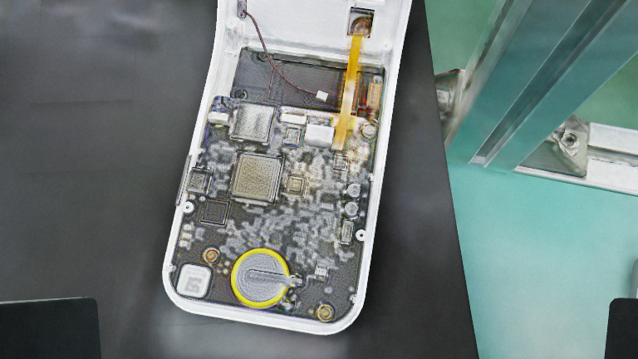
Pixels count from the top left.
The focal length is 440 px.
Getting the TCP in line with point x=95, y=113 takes 10.1 centimeters to the left and 3.9 centimeters up.
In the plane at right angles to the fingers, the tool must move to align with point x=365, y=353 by 1.1 centimeters to the right and 4.7 centimeters down.
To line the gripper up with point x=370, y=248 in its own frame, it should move 1.3 centimeters to the right and 1.0 centimeters down.
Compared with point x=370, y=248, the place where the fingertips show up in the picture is lower.
